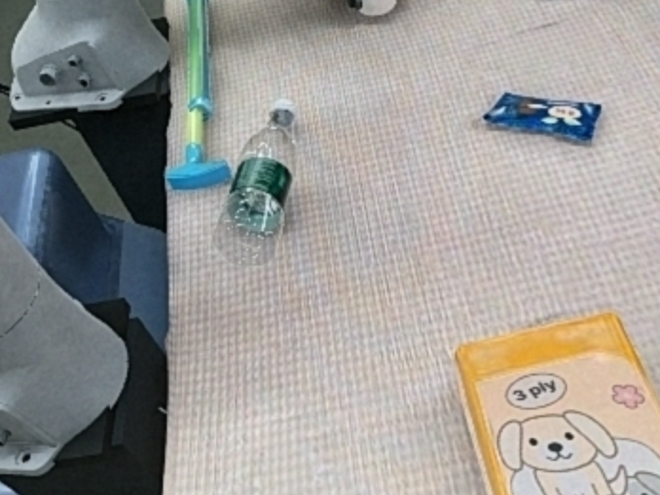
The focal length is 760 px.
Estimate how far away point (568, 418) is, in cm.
52.9
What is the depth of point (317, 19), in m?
1.042
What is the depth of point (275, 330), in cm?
73.5
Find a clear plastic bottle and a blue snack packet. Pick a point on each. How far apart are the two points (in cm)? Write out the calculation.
Clear plastic bottle: at (266, 175), depth ~ 77.9 cm
Blue snack packet: at (558, 118), depth ~ 81.6 cm
Gap in the image plane ~ 31.5 cm
Depth gap = 81.6 - 77.9 = 3.7 cm
Straight-line distance = sqrt(gap in the image plane**2 + depth gap**2) = sqrt(31.5**2 + 3.7**2) = 31.7 cm
